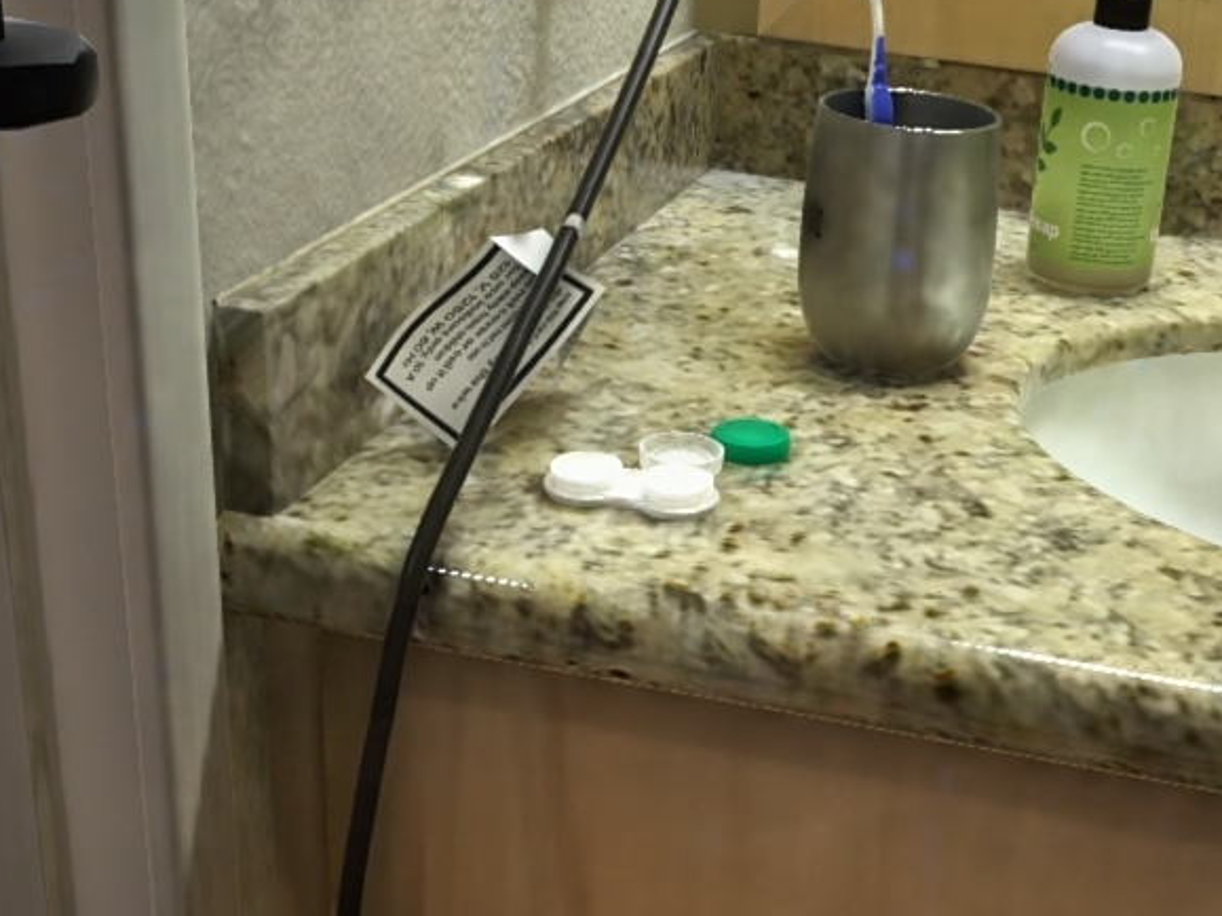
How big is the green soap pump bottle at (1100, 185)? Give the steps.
Physical size ~ 12.8 cm
Opposite edges: (1087, 293), (1119, 31)
Size in pixels = sqrt((1119 - 1087)**2 + (293 - 31)**2) = 264 px
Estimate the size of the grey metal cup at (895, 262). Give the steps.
Physical size ~ 13.2 cm
Opposite edges: (886, 373), (910, 88)
Size in pixels = sqrt((910 - 886)**2 + (373 - 88)**2) = 286 px
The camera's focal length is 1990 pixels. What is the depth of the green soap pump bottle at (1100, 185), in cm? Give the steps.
Depth = focal length * physical size / size in pixels = 1990 * 12.8 / 264 = 96.5 cm
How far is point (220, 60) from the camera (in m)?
0.639
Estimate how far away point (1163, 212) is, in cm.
112.6
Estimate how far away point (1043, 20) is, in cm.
109.4
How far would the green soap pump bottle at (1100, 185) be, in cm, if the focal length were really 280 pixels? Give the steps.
Depth = focal length * physical size / size in pixels = 280 * 12.8 / 264 = 13.6 cm
